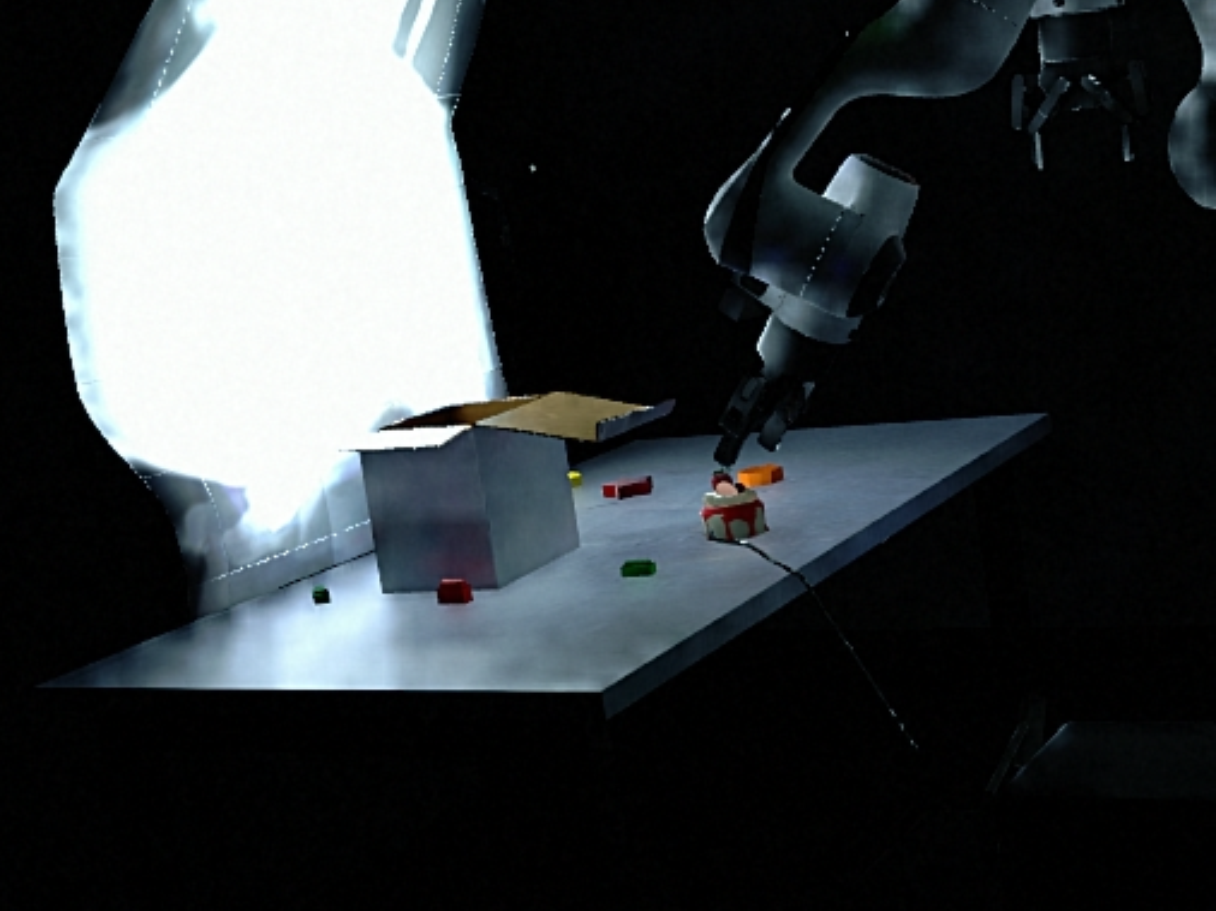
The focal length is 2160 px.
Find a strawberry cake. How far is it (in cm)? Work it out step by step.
Position in the image: (731, 517)
Edges: (701, 510), (759, 499)
Span in the image = sqrt((759 - 701)^2 + (510 - 499)^2) = 59 px
Actual span: about 6.0 cm
Distance = focal length * actual span / span in the image = 2160 * 6.0 / 59 = 219.7 cm
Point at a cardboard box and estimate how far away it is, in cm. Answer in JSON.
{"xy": [479, 508], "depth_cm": 214.5}
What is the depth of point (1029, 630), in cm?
271.5
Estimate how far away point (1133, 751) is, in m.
1.53
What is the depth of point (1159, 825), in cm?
142.0
